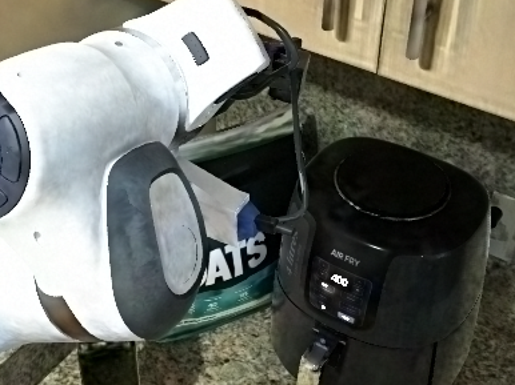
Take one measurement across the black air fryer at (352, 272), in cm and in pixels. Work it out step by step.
Actual span ≈ 27.4 cm
Edge pixels: (279, 258), (480, 298)
Apparent span = √((480 - 279)² + (298 - 258)²) = 205 px
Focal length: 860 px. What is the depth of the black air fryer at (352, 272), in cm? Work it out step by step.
Depth = focal length × actual span / apparent span = 860 × 27.4 / 205 = 114.9 cm
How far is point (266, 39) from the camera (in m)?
1.314
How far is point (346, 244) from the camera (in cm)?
107.0
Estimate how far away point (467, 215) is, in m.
1.088
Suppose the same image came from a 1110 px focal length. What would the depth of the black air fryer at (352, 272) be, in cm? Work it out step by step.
Depth = focal length × actual span / apparent span = 1110 × 27.4 / 205 = 148.4 cm
